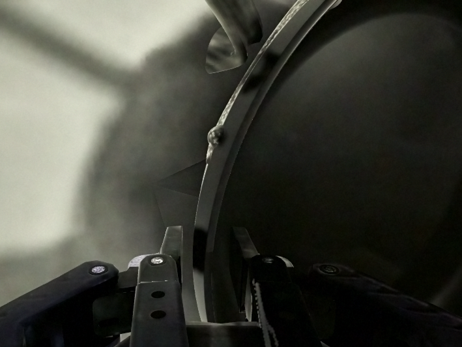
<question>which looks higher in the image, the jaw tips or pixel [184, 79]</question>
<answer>pixel [184, 79]</answer>
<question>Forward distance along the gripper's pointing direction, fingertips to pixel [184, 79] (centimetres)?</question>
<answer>3.4</answer>
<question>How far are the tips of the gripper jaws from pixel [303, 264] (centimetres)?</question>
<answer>8.5</answer>
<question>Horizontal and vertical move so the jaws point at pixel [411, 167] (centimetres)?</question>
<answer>right: 13.0; up: 2.5</answer>
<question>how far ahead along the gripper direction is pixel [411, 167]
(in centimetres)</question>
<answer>6.7</answer>
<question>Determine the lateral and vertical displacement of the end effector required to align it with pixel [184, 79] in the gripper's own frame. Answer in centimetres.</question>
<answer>left: 1.0; up: 7.5</answer>
